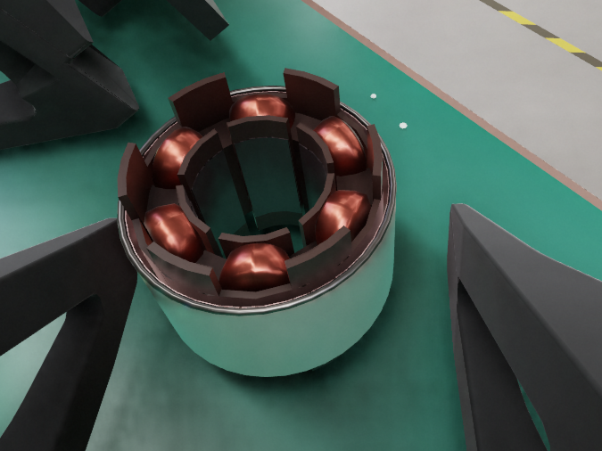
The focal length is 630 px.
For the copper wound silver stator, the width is 1.7 in.
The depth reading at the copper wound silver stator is 4.3 in.
